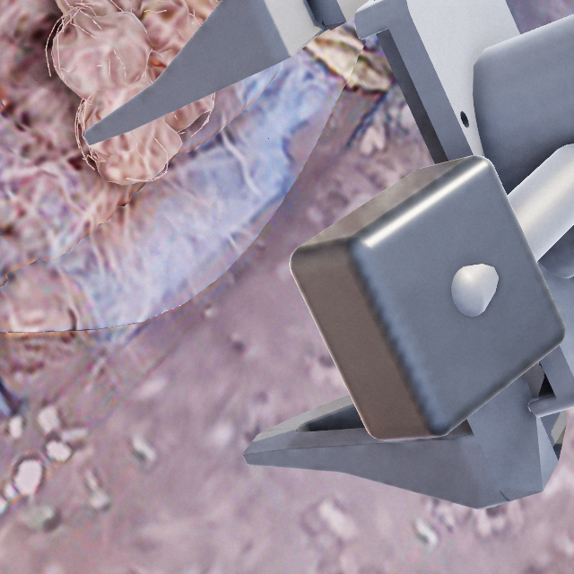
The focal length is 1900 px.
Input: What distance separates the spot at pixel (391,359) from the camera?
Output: 34.9cm
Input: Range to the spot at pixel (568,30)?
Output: 41.9cm
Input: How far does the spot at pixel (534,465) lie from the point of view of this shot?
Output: 43.5cm
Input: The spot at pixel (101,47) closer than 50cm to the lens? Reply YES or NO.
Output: NO
